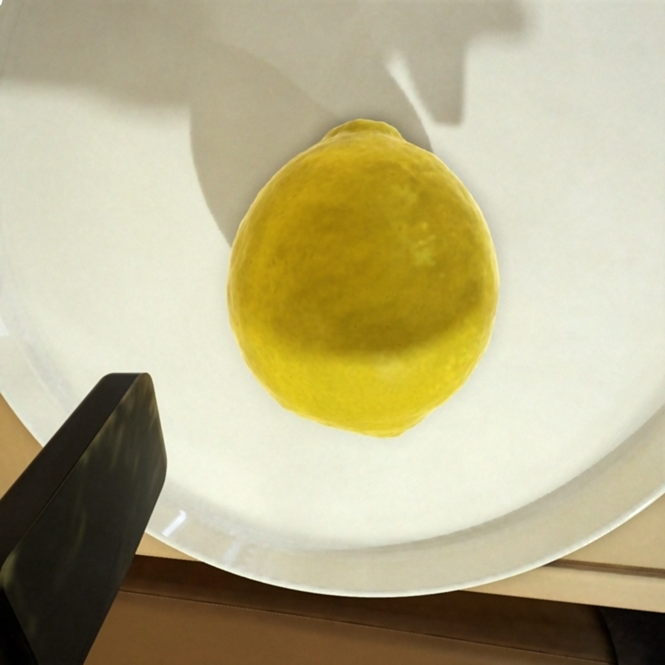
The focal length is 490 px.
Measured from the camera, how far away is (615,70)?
131mm

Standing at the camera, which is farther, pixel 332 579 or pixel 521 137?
pixel 332 579

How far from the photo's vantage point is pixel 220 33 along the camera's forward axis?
0.144 m

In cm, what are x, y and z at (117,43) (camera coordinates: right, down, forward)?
(-6.5, -8.7, 14.9)

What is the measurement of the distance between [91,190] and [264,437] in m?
0.106

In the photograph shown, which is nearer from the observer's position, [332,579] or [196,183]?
[196,183]

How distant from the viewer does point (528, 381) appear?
0.541 feet

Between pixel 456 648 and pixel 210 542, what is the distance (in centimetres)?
16.6

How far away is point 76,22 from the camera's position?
0.149 metres

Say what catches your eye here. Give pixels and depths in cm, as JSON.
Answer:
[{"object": "yellow lemon", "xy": [351, 298], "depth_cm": 9.6}]

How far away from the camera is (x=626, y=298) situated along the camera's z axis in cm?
15.1

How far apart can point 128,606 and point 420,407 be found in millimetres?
289

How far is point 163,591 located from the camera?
30.4 cm

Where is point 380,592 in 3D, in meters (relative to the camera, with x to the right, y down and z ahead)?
(0.018, 0.099, 0.188)

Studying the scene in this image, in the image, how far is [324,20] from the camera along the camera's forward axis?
13.8 centimetres

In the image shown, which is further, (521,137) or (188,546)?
(188,546)

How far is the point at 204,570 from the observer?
0.312 m

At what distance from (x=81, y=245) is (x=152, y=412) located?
0.121 metres
